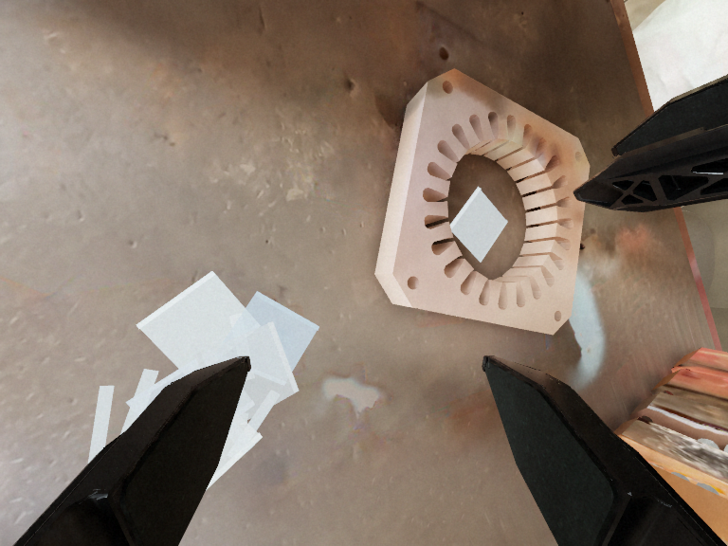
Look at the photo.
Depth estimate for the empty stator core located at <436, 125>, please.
The camera is 0.149 metres from the empty stator core located at <436, 125>.

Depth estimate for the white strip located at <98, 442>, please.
The camera is 0.113 metres from the white strip located at <98, 442>.

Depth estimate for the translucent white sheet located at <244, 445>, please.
The camera is 0.122 metres from the translucent white sheet located at <244, 445>.

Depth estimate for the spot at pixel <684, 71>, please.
The camera is 0.693 metres from the spot at pixel <684, 71>.

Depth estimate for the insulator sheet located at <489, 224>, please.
The camera is 0.186 metres from the insulator sheet located at <489, 224>.

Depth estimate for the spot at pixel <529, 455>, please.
The camera is 0.074 metres from the spot at pixel <529, 455>.

